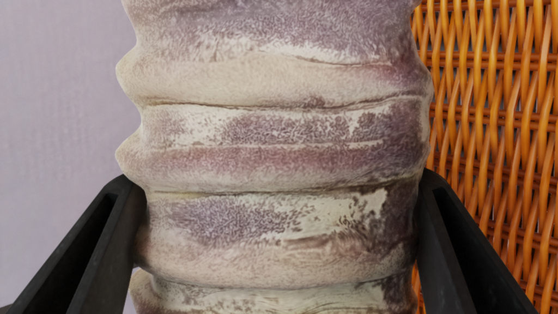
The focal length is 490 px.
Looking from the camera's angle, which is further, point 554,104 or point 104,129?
point 104,129

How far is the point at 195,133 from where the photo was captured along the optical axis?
0.096m

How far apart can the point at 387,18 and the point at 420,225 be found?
0.146 ft

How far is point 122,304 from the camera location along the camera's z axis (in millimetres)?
100

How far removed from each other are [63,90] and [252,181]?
0.126 m

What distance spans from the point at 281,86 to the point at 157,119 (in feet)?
0.090

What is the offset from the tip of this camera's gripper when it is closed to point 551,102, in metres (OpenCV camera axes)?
(0.100, -0.025, 0.057)

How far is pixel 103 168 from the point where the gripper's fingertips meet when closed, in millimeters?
113

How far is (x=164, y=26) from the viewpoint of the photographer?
0.097 m

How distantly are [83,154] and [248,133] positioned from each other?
128 millimetres

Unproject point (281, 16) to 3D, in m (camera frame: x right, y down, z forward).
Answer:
(0.000, -0.027, 0.092)

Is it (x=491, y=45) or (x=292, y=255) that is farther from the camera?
(x=491, y=45)

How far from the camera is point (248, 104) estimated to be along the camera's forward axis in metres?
0.092

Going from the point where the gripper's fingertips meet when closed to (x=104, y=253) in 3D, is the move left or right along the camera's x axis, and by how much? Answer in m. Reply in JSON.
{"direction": "left", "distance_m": 0.031}

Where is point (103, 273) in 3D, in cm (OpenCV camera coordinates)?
(-3.2, 2.2, 9.0)

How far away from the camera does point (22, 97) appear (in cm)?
17.8

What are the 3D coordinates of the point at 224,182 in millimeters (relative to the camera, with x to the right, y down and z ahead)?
(-10, 5, 93)

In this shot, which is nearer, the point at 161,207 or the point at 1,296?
the point at 161,207

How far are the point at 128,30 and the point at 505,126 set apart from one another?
0.508ft

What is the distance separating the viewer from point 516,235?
192mm

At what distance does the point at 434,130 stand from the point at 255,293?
0.458ft

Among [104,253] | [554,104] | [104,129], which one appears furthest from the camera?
[104,129]

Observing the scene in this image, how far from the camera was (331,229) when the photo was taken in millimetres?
97

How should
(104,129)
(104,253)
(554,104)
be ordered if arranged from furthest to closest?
1. (104,129)
2. (554,104)
3. (104,253)

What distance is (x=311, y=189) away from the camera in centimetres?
9.6

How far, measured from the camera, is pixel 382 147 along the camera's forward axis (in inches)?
3.77

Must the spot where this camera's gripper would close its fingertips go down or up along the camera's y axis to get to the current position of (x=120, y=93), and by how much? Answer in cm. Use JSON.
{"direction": "up", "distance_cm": 3.2}
